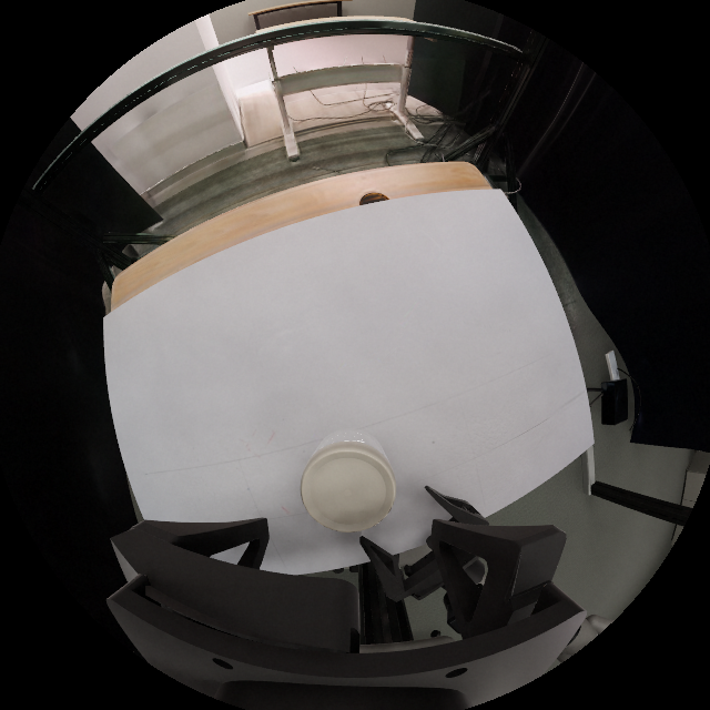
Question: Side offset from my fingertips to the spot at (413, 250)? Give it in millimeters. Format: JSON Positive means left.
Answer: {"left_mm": -85}

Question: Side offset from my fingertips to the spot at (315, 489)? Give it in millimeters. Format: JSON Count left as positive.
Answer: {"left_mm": 30}

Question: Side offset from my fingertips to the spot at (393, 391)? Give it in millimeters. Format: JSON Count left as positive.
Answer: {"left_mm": -50}

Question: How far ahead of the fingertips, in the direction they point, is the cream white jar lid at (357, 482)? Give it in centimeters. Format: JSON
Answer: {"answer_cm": 7.9}

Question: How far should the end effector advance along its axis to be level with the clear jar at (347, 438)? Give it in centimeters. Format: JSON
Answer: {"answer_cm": 10.6}

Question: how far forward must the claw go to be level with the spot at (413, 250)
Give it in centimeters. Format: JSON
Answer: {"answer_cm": 18.8}

